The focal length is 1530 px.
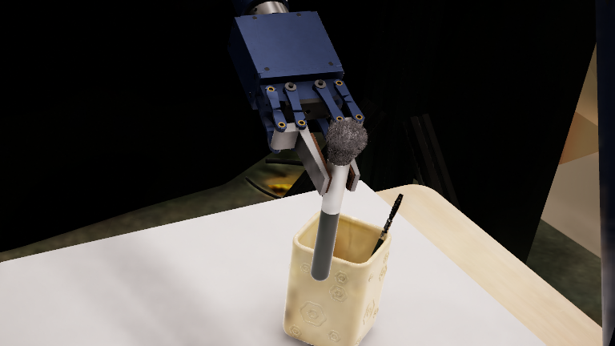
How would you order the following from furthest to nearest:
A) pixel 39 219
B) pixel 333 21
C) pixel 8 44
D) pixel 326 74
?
pixel 333 21 > pixel 39 219 > pixel 8 44 > pixel 326 74

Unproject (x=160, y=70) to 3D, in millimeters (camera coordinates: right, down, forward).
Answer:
(-269, -187, 2801)

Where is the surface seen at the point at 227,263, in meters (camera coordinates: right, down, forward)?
(-0.084, 0.095, 1.604)

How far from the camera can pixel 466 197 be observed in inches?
117.19

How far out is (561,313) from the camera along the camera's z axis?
5.363ft

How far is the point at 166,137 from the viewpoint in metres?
2.891

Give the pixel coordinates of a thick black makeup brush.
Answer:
(354,142)

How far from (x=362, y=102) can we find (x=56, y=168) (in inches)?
22.12

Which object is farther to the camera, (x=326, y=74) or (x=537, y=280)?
(x=537, y=280)

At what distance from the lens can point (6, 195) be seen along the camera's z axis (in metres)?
2.696

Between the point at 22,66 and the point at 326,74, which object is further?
the point at 22,66

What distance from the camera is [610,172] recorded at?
0.176m

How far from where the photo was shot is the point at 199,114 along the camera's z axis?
9.562 ft

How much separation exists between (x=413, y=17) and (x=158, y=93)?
495 millimetres

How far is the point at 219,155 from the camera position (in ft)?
9.838

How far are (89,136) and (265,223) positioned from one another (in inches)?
44.83

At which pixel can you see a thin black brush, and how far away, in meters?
[383,235], 1.485 meters

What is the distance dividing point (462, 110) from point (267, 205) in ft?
4.430

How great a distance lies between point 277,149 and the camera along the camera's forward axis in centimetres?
133.3
